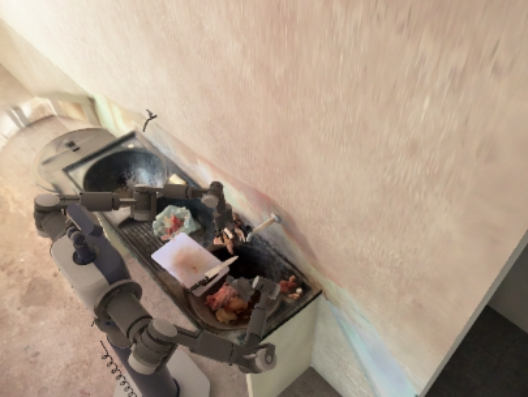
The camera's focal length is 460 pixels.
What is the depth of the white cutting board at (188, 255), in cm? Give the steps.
Physical span: about 20.6 cm
Endpoints: (172, 275), (199, 244)
Span in pixels = sqrt((199 - 172)^2 + (275 - 244)^2) = 41 px
Depth = focal length * physical span / span in pixels = 460 * 20.6 / 41 = 231.1 cm
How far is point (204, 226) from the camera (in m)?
2.46
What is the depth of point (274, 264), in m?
2.16
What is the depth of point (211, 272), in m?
2.12
